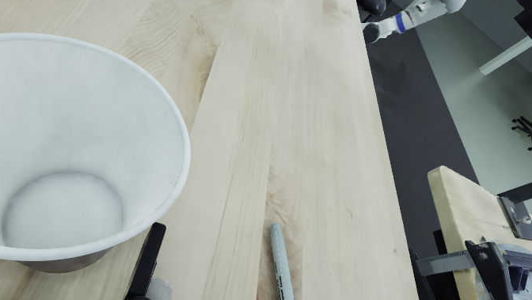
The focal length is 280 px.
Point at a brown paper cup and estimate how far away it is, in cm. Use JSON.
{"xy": [64, 165], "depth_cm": 17.7}
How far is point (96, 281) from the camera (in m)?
0.171
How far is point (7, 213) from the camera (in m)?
0.158
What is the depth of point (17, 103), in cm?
12.6
